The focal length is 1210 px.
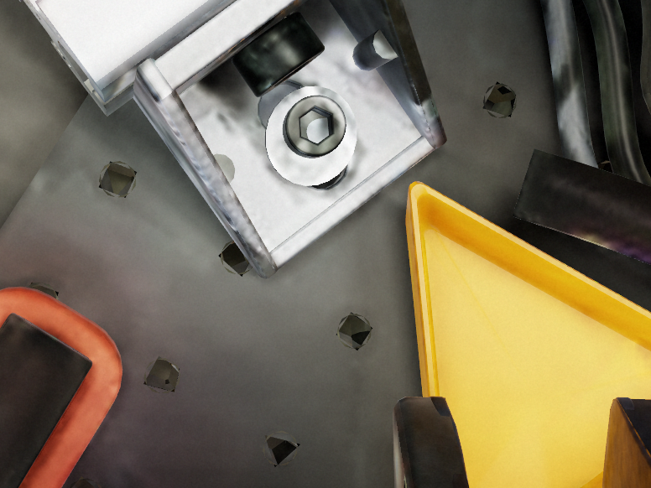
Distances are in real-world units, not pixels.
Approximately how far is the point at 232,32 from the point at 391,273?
62mm

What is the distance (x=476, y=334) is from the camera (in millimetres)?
217

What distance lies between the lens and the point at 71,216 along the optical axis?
21.2cm

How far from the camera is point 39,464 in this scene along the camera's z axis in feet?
0.67

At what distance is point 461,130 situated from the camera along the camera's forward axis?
224 millimetres

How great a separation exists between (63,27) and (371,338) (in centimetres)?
8.2

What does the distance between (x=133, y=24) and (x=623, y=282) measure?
108 millimetres

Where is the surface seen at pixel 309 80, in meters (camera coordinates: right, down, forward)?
(-0.003, -0.029, 0.215)

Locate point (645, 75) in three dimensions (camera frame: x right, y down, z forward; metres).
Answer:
(0.055, -0.029, 0.209)

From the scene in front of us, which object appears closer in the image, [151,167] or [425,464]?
[425,464]

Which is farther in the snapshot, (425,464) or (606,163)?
(606,163)

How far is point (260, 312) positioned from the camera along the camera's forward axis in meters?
0.22

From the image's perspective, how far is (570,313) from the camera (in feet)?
0.72

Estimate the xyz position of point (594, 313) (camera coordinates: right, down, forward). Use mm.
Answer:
(49, 13, 220)

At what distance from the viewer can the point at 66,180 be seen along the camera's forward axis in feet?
0.70

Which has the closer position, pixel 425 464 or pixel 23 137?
pixel 425 464

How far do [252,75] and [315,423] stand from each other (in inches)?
2.58

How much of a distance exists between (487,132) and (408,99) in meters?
0.02

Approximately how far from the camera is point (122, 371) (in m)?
0.21

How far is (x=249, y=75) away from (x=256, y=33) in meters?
0.01

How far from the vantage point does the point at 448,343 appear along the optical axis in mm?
216
